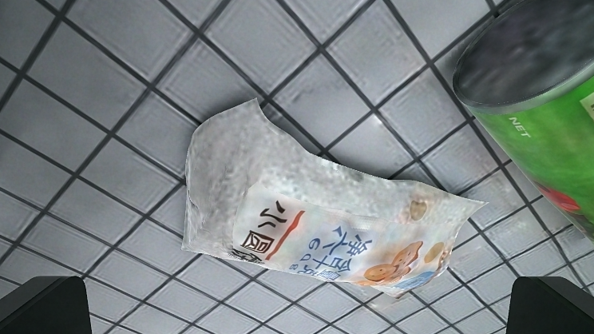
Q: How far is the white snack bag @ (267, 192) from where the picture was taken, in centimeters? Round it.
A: 18 centimeters
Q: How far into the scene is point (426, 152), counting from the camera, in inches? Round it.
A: 8 inches
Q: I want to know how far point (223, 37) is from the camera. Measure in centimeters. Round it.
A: 16 centimeters
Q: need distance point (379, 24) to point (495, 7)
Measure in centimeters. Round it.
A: 6 centimeters
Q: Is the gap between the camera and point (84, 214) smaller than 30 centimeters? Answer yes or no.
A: Yes
